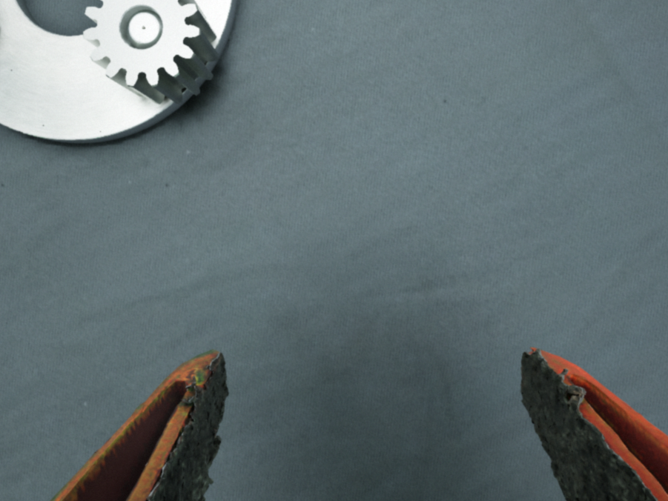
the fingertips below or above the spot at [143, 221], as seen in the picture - Below.
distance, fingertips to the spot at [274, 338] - 10 cm.
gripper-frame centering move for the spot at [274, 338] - Left: 3 cm and down: 5 cm.
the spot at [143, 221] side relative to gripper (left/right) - Left.
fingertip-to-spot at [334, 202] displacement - Left: 1 cm, up: 1 cm and forward: 11 cm.
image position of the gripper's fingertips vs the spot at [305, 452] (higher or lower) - Higher.
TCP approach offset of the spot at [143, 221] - 10 cm.
